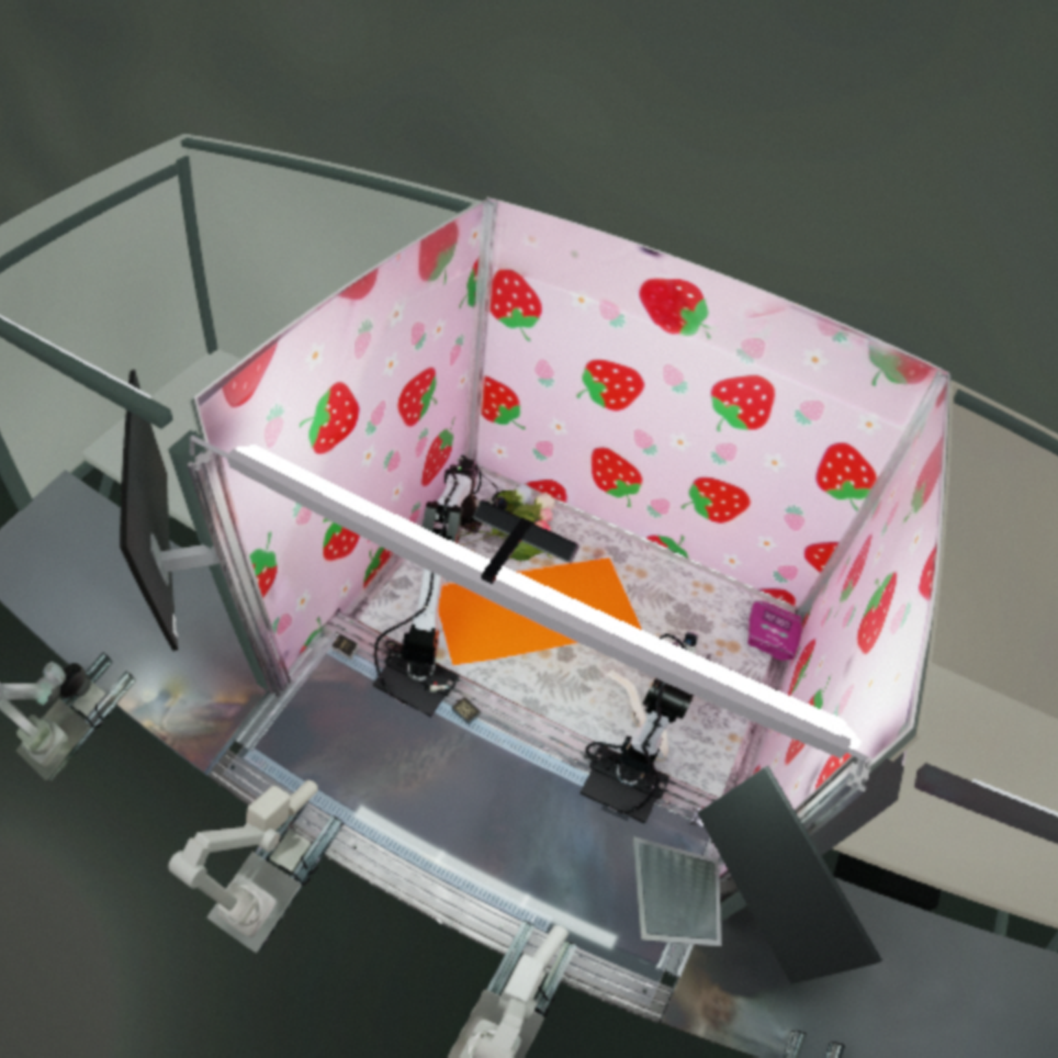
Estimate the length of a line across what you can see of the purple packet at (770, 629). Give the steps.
Actual size ≈ 17.7 cm
Endpoints: (747, 619), (800, 642)
Size in the image = √((800 - 747)² + (642 - 619)²) = 58 px
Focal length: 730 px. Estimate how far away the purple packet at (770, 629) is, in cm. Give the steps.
Depth = focal length · actual size / size in the image = 730 · 17.7 / 58 = 222.8 cm
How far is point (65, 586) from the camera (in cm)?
182.6
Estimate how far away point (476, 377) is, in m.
2.164
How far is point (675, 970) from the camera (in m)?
1.473
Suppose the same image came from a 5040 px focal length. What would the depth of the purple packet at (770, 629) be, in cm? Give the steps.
Depth = focal length · actual size / size in the image = 5040 · 17.7 / 58 = 1538.1 cm
